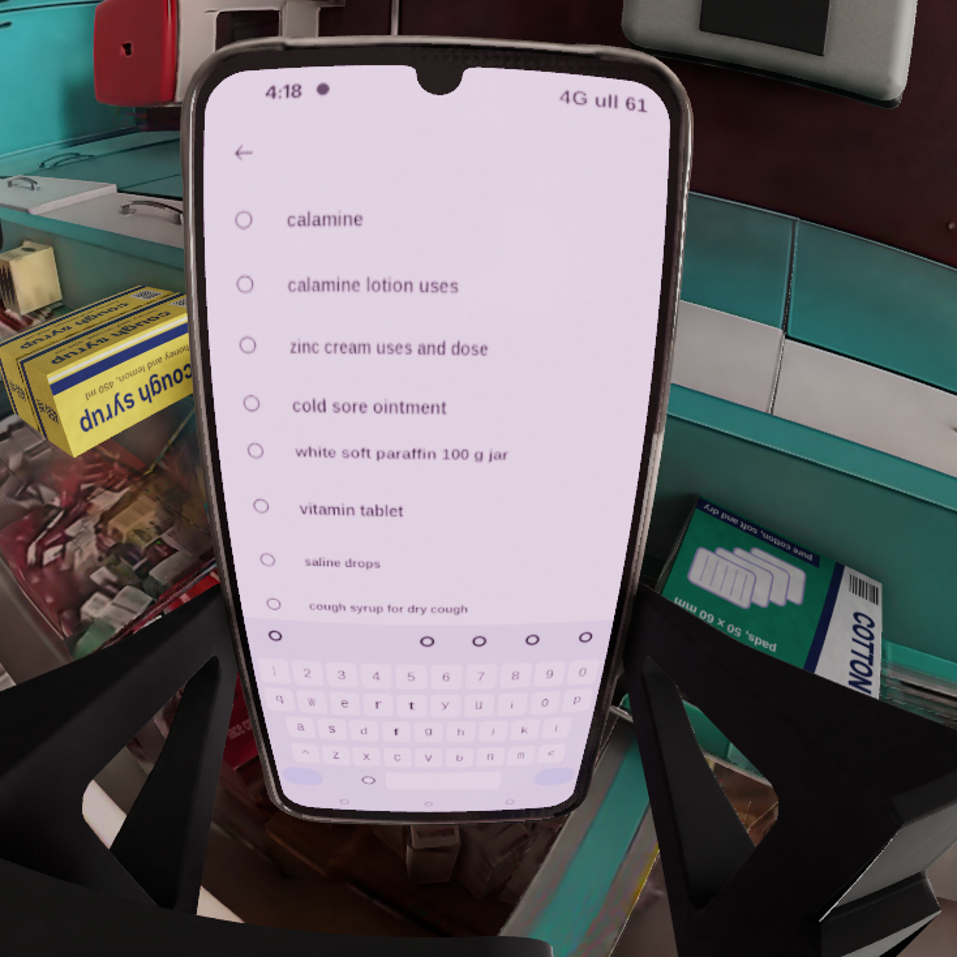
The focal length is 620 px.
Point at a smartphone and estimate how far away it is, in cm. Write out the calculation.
Pixel: (404, 596)
Opposite edges: (197, 430), (664, 430)
Size in the image = 664 - 197 = 467 px
True size ~ 7.6 cm
Depth = focal length * true size / size in the image = 620 * 7.6 / 467 = 10.1 cm
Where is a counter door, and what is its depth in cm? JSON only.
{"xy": [853, 295], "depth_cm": 59.8}
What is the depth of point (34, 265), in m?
0.64
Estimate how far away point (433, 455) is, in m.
0.10
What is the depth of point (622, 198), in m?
0.09
